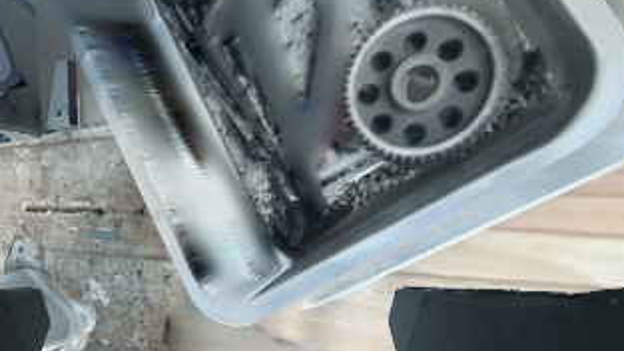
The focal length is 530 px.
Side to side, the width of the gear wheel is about 71 millimetres.
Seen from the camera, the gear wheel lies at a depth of 244 millimetres.
